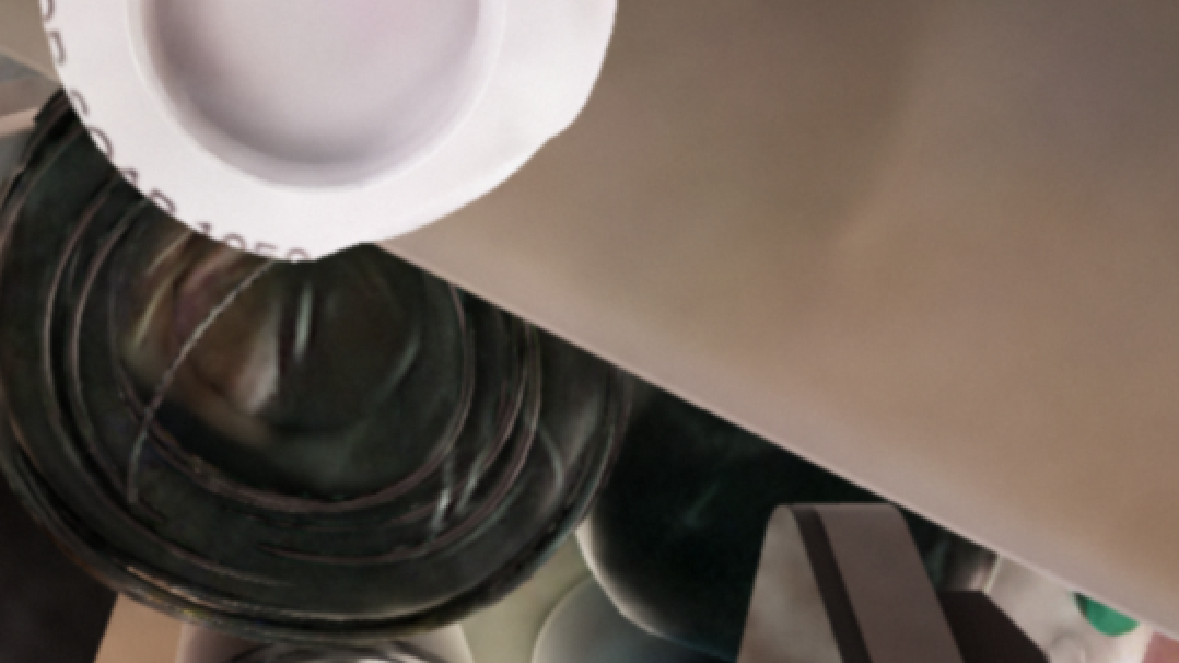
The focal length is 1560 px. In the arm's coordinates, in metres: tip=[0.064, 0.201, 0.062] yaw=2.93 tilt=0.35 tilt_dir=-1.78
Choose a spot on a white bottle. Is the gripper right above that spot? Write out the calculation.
White bottle: pixel (324, 33)
Where the gripper would land: (337, 206)
Offset right in the image ≈ 0.000 m
Offset up in the image ≈ 0.029 m
Image right, in the arm's axes = (cos(yaw), sin(yaw)) = (cos(2.93), sin(2.93)) = (-0.978, 0.210)
Image up, in the arm's axes = (-sin(yaw), cos(yaw)) = (-0.210, -0.978)
Move = offset right · image right + offset up · image up = 0.000 · (-0.978, 0.210) + 0.029 · (-0.210, -0.978) = (-0.006, -0.028) m
Target = tip + move = (0.064, 0.201) + (-0.006, -0.028) = (0.058, 0.173) m
Length of the move = √((-0.006)² + (-0.028)²) = 0.029 m
Lined up (within 0.02 m)? 0.029 ≥ 0.02, so no
